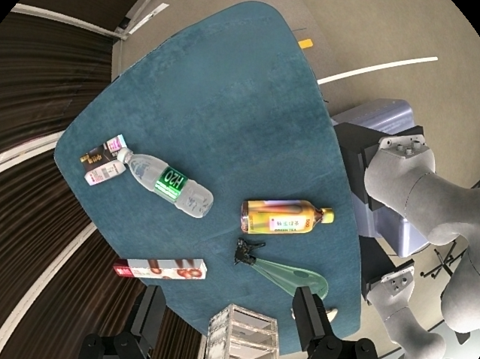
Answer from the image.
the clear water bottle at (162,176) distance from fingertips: 31 cm
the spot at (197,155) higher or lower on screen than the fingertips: Higher
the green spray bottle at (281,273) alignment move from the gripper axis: Right by 12 cm, down by 28 cm
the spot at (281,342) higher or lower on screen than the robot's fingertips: Lower
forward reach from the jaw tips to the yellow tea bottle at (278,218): 26 cm
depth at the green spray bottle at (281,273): 49 cm
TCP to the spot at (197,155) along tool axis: 33 cm
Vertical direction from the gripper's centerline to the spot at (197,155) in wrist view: Up
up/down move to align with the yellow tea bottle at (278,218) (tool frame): Down by 10 cm
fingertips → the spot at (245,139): 33 cm
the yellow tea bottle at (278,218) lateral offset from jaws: Right by 9 cm
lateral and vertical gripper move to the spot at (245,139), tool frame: Right by 2 cm, up by 4 cm
